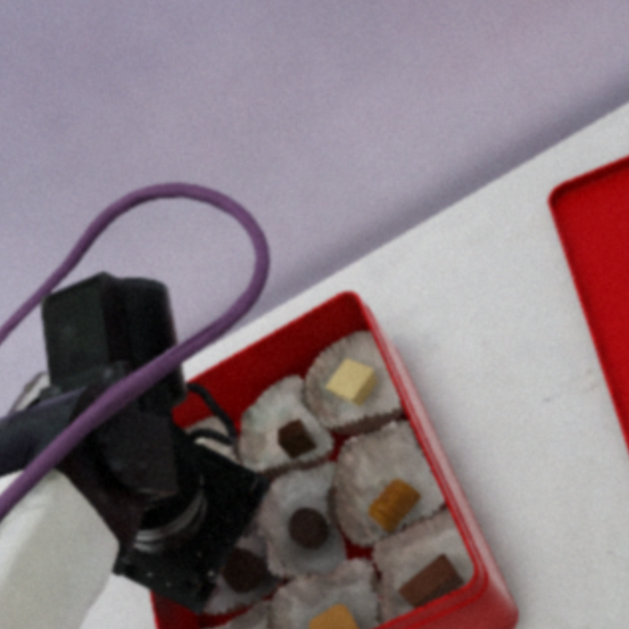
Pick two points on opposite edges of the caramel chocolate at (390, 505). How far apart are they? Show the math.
Actual span ≈ 3.2 cm
Endpoints: (376, 523), (409, 484)
Span in pixels = √((409 − 376)² + (523 − 484)²) = 51 px
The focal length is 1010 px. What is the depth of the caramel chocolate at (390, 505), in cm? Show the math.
Depth = focal length × actual span ÷ span in pixels = 1010 × 3.2 ÷ 51 = 63.4 cm
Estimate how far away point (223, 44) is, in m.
0.661
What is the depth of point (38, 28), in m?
0.629
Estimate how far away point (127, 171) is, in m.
0.715
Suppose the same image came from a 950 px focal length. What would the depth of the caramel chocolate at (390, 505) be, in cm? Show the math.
Depth = focal length × actual span ÷ span in pixels = 950 × 3.2 ÷ 51 = 59.6 cm
